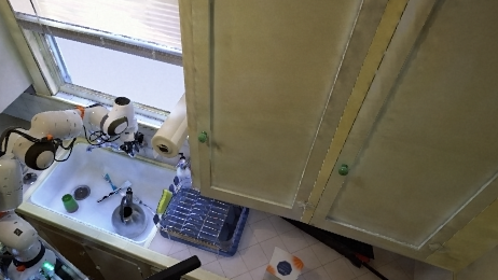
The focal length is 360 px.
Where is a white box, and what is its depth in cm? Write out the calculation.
Location: (284, 274)
Endpoints: (268, 264), (297, 279)
Size in the image = √((297 − 268)² + (279 − 264)²) = 33 px
True size ≈ 13.2 cm
Depth = focal length × true size / size in the image = 360 × 13.2 / 33 = 144.0 cm
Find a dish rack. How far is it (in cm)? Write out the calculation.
Location: (201, 217)
Endpoints: (168, 203), (240, 239)
Size in the image = √((240 − 168)² + (239 − 203)²) = 80 px
True size ≈ 41.4 cm
Depth = focal length × true size / size in the image = 360 × 41.4 / 80 = 186.3 cm
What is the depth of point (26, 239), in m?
1.294
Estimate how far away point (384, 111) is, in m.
0.901
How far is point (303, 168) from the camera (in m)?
1.177
